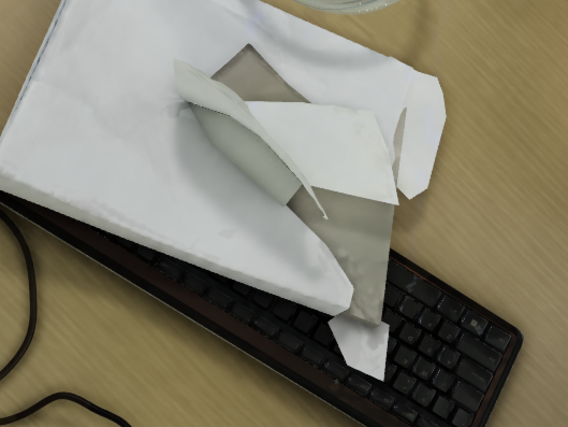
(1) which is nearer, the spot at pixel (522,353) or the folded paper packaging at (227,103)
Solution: folded paper packaging at (227,103)
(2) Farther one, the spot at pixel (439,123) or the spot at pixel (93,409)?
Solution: spot at pixel (439,123)
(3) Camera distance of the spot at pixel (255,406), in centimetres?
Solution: 70.7
